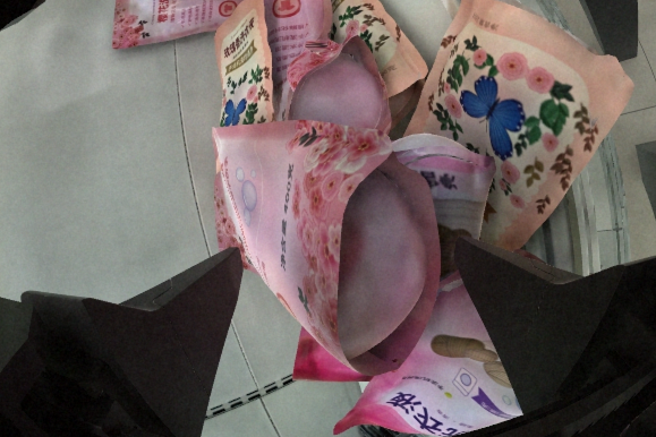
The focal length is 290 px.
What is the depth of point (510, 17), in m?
0.07
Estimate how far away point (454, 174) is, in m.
0.12
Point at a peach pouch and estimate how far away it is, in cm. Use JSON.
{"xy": [248, 41], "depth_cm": 19.9}
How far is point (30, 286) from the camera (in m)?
0.18
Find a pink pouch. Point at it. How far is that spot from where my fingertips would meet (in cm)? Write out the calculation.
Where the fingertips would meet: pixel (350, 255), depth ≈ 11.1 cm
Pink pouch: pixel (344, 229), depth ≈ 9.0 cm
Forward = object depth − fingertip depth = 9.0 − 11.1 = -2.1 cm
Right of the fingertips ≈ -0.3 cm
Down from the fingertips ≈ -1.0 cm
Straight-line distance = √(forward² + right² + down²) = √((-2.1)² + (-0.3)² + (-1.0)²) = 2.3 cm
